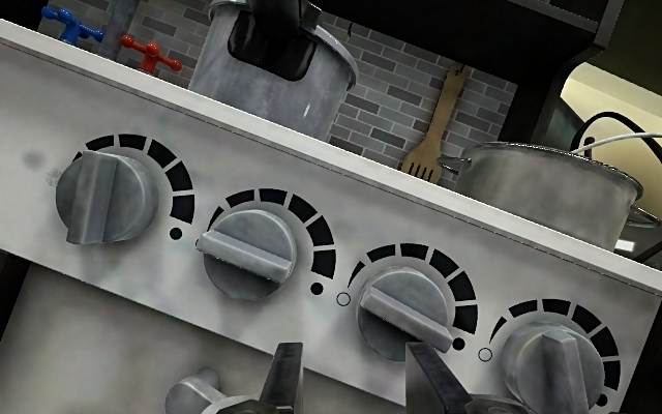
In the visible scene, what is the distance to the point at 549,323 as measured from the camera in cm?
15.7

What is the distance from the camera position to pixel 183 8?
17.00 inches

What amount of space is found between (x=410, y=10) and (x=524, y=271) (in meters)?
0.314

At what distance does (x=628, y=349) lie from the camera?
0.161 metres

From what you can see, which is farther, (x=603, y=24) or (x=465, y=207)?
(x=603, y=24)

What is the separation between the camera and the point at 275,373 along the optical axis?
8.1 cm

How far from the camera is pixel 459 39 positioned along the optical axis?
1.257ft

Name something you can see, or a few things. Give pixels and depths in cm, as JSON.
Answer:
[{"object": "hob knob", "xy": [572, 378], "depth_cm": 13.8}]

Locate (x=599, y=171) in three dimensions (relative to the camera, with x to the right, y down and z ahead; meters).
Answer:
(0.161, -0.021, 0.208)

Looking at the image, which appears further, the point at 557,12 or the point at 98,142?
the point at 557,12

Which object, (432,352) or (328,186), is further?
(328,186)

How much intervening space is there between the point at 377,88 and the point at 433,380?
0.400 metres

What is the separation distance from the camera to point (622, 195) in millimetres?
213

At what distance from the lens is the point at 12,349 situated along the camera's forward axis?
0.174 meters

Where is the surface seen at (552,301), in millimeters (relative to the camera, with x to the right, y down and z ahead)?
(103, 44, 161)

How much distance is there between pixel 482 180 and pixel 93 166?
22.4 cm

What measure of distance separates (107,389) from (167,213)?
9.5cm

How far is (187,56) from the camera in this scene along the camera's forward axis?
432mm
